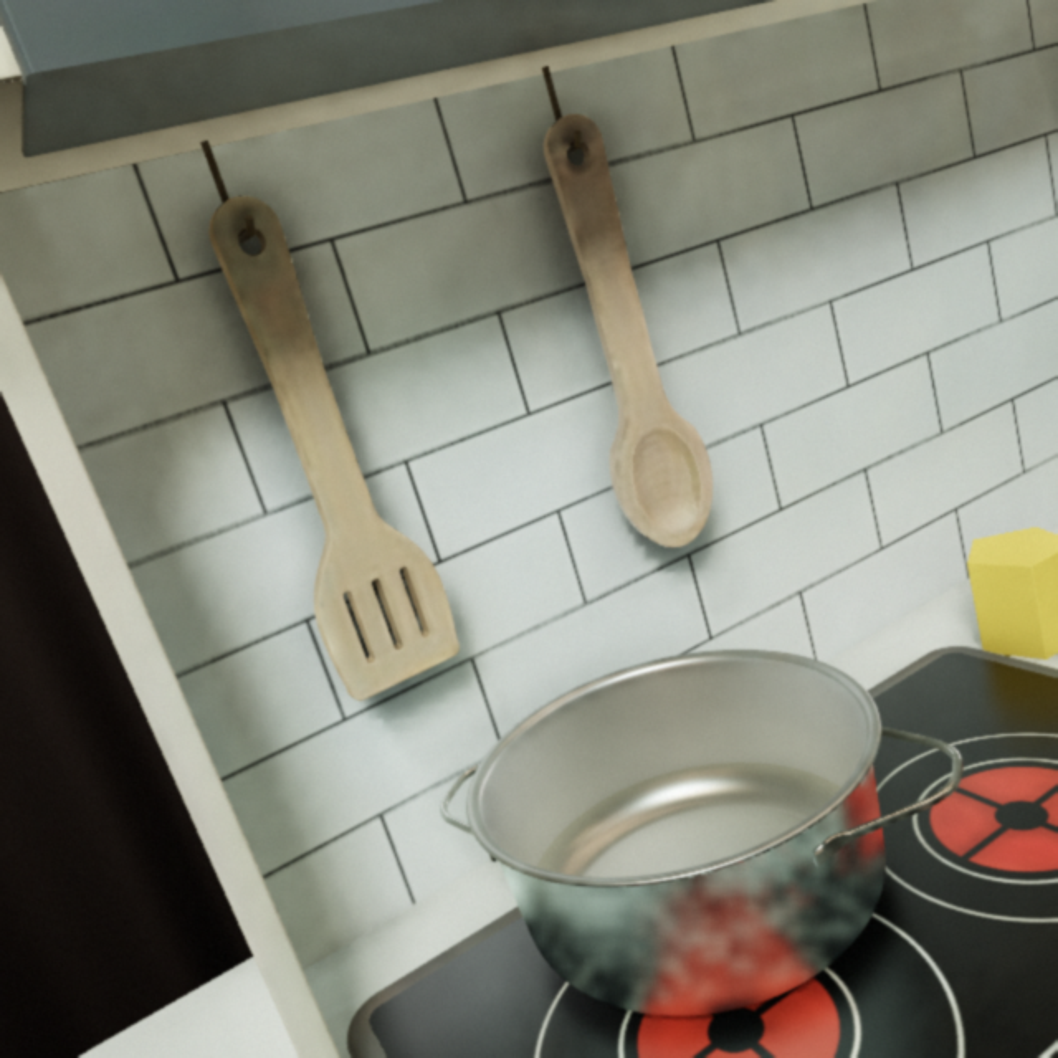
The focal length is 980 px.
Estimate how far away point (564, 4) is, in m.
0.24
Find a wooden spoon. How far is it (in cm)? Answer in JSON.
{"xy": [650, 455], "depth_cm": 34.8}
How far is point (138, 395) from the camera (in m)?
0.29
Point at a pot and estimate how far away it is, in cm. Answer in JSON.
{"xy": [746, 800], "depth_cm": 33.5}
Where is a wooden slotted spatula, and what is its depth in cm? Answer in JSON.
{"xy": [367, 536], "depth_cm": 29.9}
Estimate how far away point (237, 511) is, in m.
0.30
